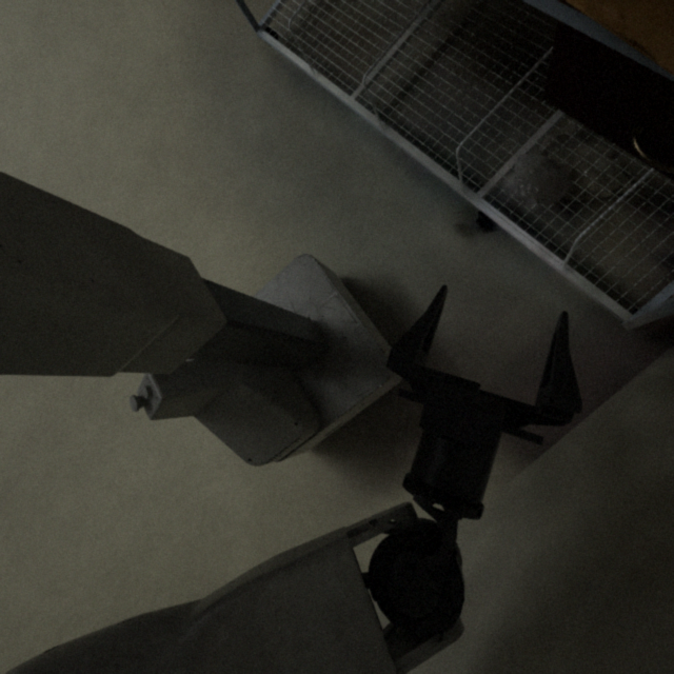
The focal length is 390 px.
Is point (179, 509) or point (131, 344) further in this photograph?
point (179, 509)

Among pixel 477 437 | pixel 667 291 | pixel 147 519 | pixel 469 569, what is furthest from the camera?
pixel 147 519

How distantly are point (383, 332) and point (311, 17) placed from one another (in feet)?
4.580

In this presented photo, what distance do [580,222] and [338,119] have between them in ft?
3.182

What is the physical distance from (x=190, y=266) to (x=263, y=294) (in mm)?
596

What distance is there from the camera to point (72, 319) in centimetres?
44.7

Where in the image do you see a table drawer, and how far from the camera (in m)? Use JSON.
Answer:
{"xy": [621, 88], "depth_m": 0.486}

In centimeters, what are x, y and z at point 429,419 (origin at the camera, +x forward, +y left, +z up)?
(22.4, -5.3, -4.8)

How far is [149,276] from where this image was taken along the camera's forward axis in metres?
0.561

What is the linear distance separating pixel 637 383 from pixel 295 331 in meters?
0.918

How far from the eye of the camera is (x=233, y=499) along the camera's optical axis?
152.1 centimetres

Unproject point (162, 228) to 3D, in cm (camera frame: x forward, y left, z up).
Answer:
(181.7, 81.3, 50.9)

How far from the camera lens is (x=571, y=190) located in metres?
1.181

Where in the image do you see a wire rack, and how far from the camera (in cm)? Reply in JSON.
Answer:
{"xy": [608, 302], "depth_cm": 106.0}

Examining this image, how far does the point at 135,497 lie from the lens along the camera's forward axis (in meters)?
1.692

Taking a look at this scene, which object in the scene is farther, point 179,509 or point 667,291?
point 179,509

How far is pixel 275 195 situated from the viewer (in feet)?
5.298

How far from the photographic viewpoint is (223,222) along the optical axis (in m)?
1.694

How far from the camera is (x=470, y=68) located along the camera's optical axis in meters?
1.383
